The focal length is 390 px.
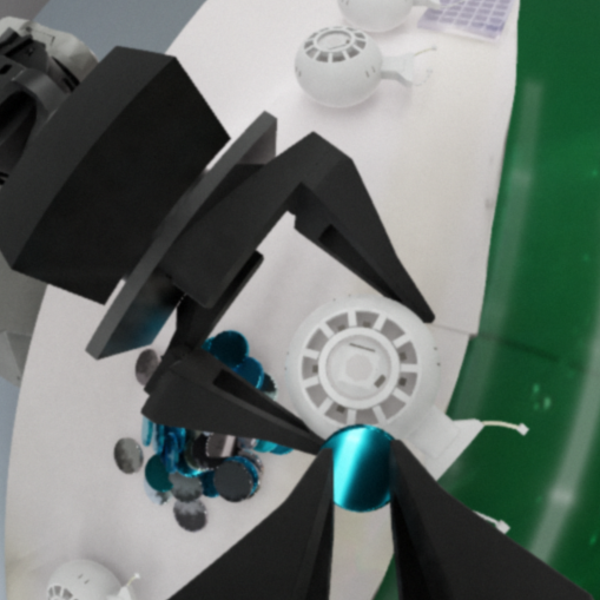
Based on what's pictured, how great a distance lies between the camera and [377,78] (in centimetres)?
24.8

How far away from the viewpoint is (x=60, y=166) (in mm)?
54

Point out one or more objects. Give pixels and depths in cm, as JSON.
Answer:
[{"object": "mirror disc", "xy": [356, 457], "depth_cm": 10.7}, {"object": "white housing", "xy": [360, 70], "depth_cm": 23.5}]

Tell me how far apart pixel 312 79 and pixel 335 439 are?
0.237 m

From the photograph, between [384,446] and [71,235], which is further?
[384,446]

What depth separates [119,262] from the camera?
0.071 meters

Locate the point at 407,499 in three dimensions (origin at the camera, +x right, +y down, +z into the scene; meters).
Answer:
(0.022, 0.041, 0.071)

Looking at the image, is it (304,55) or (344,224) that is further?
(304,55)

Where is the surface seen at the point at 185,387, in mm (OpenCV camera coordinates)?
(-37, 27, 122)

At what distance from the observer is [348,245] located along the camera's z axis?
0.581 feet

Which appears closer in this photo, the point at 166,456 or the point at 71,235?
the point at 71,235

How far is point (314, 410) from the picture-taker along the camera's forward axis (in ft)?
0.456

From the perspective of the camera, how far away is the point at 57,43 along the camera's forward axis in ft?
0.465

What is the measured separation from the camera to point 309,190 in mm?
129

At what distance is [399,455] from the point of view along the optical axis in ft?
0.293

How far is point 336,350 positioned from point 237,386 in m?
0.054

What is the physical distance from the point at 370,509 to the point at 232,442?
0.150m

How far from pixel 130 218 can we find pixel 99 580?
11.04 inches
